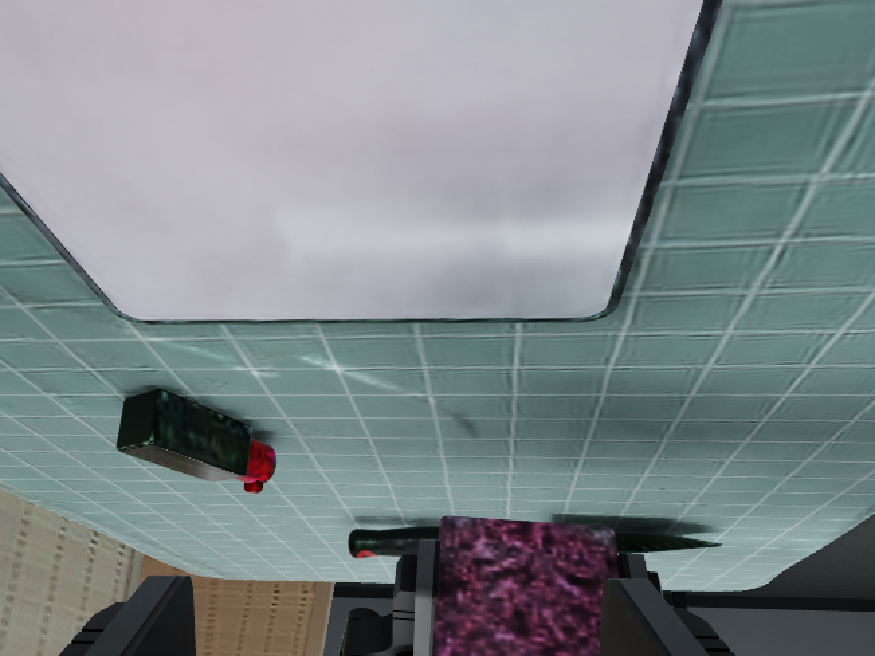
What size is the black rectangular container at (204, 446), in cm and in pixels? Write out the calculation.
Actual size: about 10.7 cm
Opposite edges: (122, 414), (276, 465)
Size in the image = sqrt((276 - 122)^2 + (465 - 414)^2) = 162 px
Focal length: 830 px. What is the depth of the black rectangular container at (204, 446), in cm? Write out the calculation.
Depth = focal length * actual size / size in the image = 830 * 10.7 / 162 = 54.8 cm
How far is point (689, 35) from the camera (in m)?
0.215
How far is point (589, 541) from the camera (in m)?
0.267
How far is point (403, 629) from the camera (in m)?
0.268
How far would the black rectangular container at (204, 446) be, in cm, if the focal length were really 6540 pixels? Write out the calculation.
Depth = focal length * actual size / size in the image = 6540 * 10.7 / 162 = 432.0 cm
